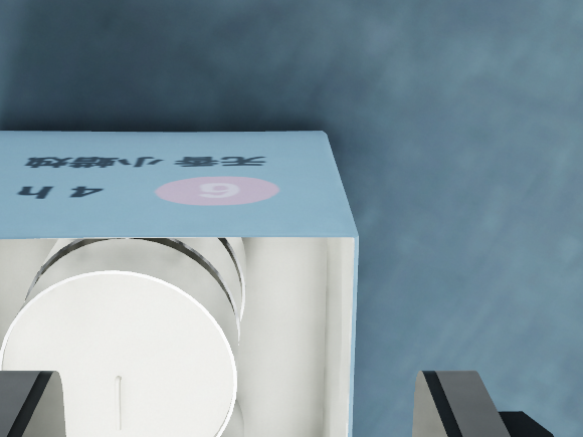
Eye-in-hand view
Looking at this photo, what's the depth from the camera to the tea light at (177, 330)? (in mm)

145 mm, roughly.

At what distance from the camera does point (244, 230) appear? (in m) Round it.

Maybe 0.14 m.

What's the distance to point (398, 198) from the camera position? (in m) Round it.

The camera is 0.21 m from point (398, 198).

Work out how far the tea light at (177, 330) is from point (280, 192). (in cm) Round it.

roughly 3 cm

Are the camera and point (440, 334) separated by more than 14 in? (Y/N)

N

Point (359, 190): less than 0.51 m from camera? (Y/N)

Y

